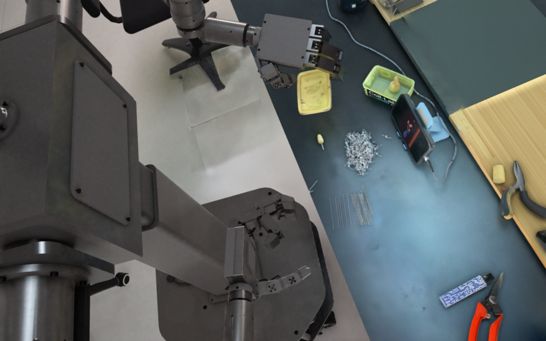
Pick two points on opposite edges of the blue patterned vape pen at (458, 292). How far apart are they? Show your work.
True size ~ 10.9 cm
Opposite edges: (441, 302), (492, 275)
Apparent size = sqrt((492 - 441)**2 + (302 - 275)**2) = 58 px
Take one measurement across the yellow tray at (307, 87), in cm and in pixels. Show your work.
True size ~ 7.8 cm
Opposite edges: (297, 93), (331, 90)
Apparent size = sqrt((331 - 297)**2 + (93 - 90)**2) = 34 px
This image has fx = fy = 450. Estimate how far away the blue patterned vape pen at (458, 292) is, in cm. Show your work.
Distance = focal length * true size / apparent size = 450 * 10.9 / 58 = 84.6 cm
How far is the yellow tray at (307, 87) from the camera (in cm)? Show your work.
Distance = focal length * true size / apparent size = 450 * 7.8 / 34 = 103.2 cm
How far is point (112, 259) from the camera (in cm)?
70.1
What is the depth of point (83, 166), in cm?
61.9
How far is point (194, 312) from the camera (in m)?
1.415
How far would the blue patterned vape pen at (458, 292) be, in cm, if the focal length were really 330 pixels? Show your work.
Distance = focal length * true size / apparent size = 330 * 10.9 / 58 = 62.0 cm
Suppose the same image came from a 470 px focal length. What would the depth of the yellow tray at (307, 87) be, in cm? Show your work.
Distance = focal length * true size / apparent size = 470 * 7.8 / 34 = 107.8 cm
